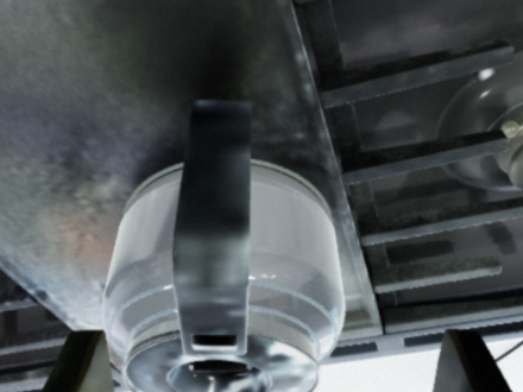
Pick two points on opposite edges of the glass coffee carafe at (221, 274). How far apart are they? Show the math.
Real size ≈ 12.9 cm
Edge pixels: (123, 210), (333, 348)
Size in the image = √((333 - 123)² + (348 - 210)²) = 251 px
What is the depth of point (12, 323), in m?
0.484
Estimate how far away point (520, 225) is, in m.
0.393
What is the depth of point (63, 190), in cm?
29.2
